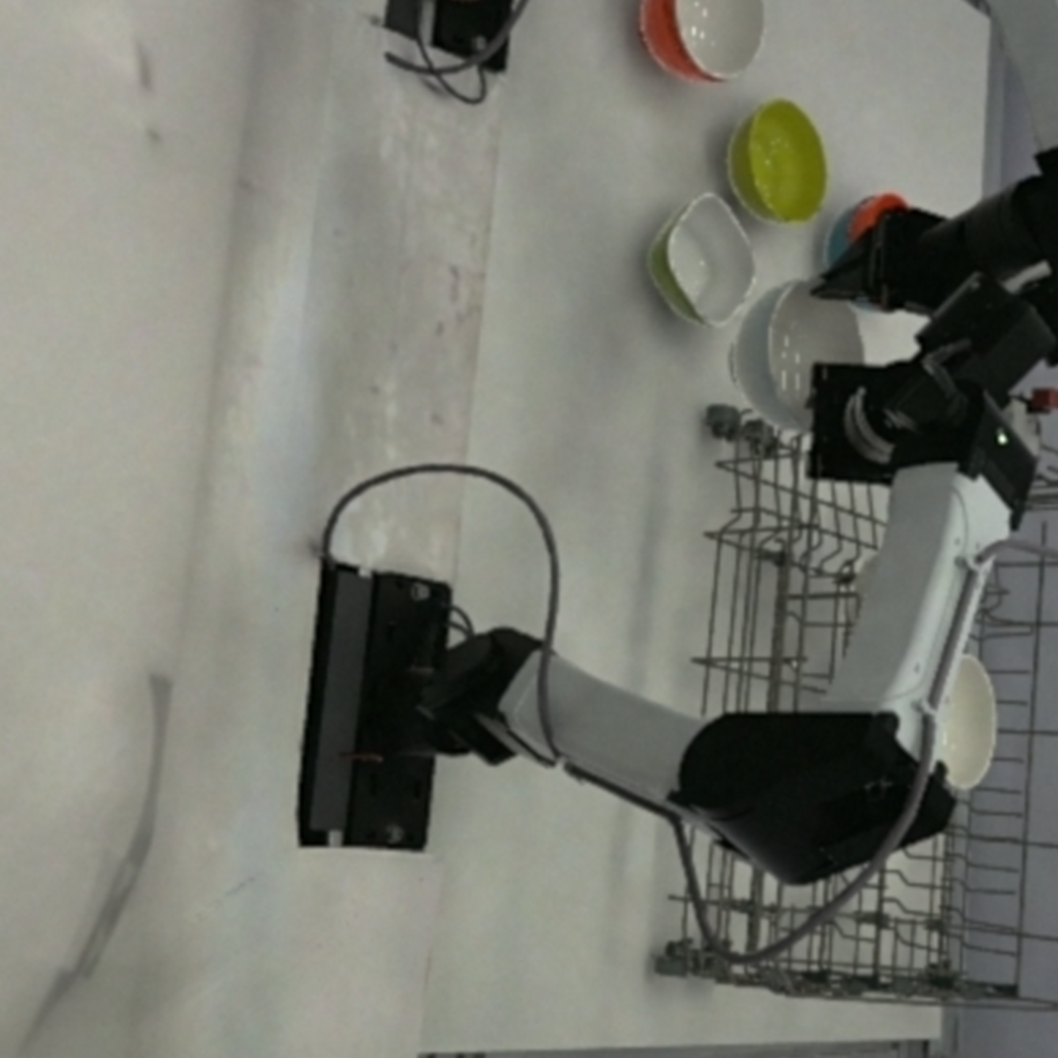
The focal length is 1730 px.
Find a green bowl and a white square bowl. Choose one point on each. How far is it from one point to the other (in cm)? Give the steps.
Green bowl: at (783, 137), depth ≈ 160.7 cm
White square bowl: at (713, 271), depth ≈ 154.0 cm
Difference across the image ≈ 15.2 cm
Depth difference = 160.7 - 154.0 = 6.7 cm
Straight-line distance = sqrt(difference across the image^2 + depth difference^2) = sqrt(15.2^2 + 6.7^2) = 16.6 cm
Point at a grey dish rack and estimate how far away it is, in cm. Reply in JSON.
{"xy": [699, 961], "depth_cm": 143.7}
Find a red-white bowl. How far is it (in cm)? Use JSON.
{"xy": [713, 1], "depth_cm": 151.8}
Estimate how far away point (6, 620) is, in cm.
105.3
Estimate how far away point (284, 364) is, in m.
1.21
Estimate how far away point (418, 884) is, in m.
1.25
